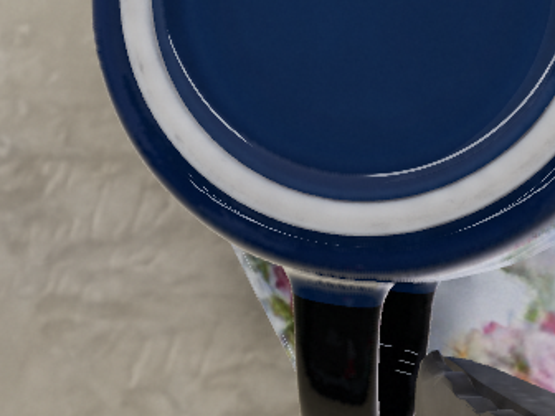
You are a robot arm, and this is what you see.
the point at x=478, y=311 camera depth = 28.1 centimetres
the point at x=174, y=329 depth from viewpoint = 29.9 centimetres
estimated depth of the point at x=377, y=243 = 19.9 centimetres
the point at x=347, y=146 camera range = 20.1 centimetres
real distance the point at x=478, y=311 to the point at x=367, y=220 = 8.9 centimetres
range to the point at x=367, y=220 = 19.8 centimetres
